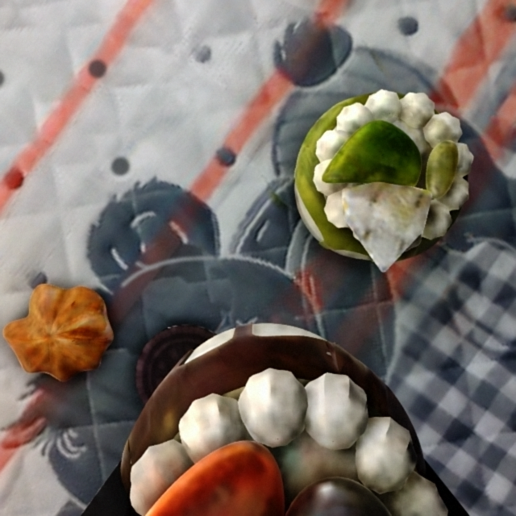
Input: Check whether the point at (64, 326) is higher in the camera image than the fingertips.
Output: Yes.
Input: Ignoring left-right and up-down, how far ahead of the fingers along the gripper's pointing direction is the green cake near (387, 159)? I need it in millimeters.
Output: Looks like 80 mm.
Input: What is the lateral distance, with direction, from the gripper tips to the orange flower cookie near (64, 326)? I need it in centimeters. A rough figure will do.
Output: 8 cm to the left, approximately.
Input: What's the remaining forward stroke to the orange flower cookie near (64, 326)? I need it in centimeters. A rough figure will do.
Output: Around 8 cm forward.
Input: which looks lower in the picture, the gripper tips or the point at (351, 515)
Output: In the picture, the point at (351, 515) appears lower than the gripper tips.
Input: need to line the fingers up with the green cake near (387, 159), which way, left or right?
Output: My answer: right.
